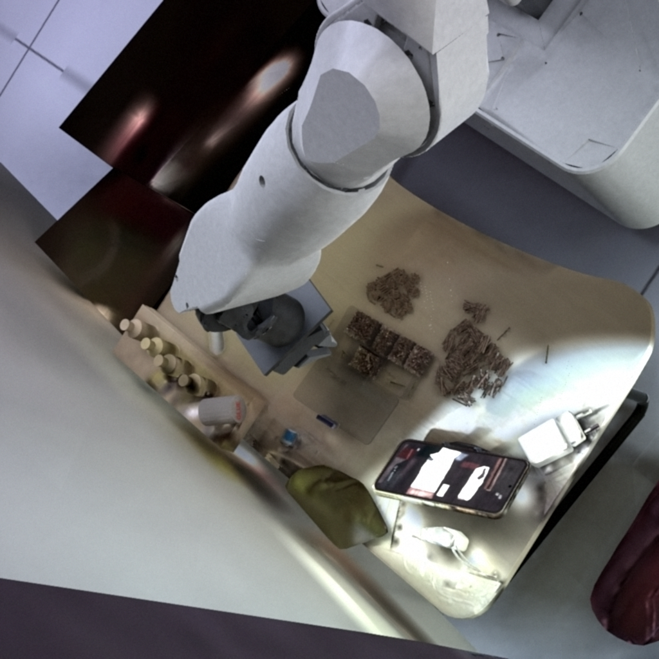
Operator: distance from camera to the phone located at (479, 474)?
[a] 30 cm [b] 139 cm [c] 298 cm [d] 65 cm
Robot: b
Operator: What's the camera depth reading for the small bottle located at (200, 383)?
[a] 300 cm [b] 158 cm
Robot: b
Operator: Estimate how far the point at (287, 240) lies from the phone located at (479, 474) in the physical scene.
[a] 18 cm [b] 8 cm [c] 38 cm
Robot: c
Operator: Work out how far the white charger plug located at (542, 438) is from the camera's viewpoint.
[a] 139 cm [b] 65 cm
Robot: a
Operator: Distance from the white charger plug located at (542, 438) to the green cloth located at (342, 500)?
[a] 23 cm [b] 42 cm [c] 74 cm
Robot: a
